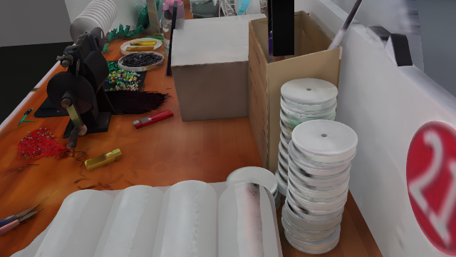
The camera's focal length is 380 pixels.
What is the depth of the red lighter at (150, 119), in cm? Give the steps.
Physical span ≈ 7.9 cm
Edges: (133, 126), (172, 112)
Apparent span = √((172 − 133)² + (126 − 112)²) = 41 px
Distance = focal length × physical span / apparent span = 380 × 7.9 / 41 = 73.2 cm
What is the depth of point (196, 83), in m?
0.68
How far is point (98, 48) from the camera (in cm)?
71.2
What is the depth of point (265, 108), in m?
0.51
